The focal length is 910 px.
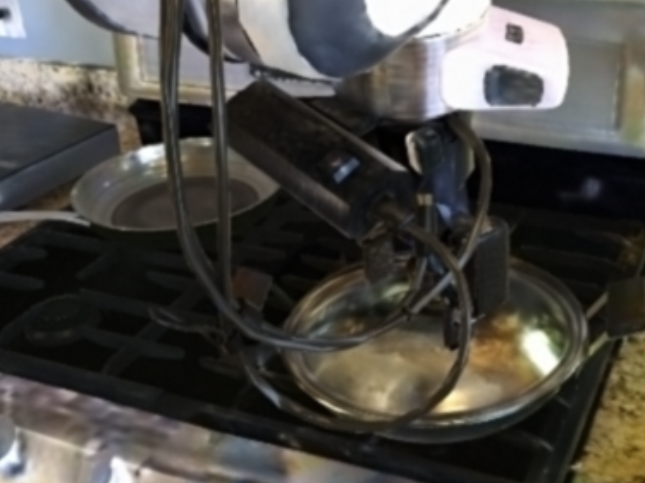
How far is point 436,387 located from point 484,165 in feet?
0.90

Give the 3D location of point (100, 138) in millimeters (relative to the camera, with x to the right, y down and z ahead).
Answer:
(-330, -155, 1403)

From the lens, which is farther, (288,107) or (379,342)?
(379,342)

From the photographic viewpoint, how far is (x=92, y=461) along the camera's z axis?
810mm

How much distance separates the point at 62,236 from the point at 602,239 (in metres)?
0.66

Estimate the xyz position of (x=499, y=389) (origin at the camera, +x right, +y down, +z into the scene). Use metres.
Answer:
(0.138, 0.115, 0.699)

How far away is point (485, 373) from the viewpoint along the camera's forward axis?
0.70 m

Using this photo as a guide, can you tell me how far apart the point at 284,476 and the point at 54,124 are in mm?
859

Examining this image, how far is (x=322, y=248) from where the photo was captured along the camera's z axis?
1132mm

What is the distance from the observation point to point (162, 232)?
1063 millimetres

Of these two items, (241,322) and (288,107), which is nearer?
(241,322)

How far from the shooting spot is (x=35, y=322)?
1.05 m

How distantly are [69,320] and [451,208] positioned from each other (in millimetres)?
633

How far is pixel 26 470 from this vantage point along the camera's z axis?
86.3 cm

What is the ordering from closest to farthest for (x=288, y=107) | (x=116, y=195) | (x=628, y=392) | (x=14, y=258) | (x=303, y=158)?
(x=303, y=158) < (x=288, y=107) < (x=628, y=392) < (x=14, y=258) < (x=116, y=195)

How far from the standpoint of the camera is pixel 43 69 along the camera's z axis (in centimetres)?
159.0

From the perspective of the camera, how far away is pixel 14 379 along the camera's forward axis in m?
0.94
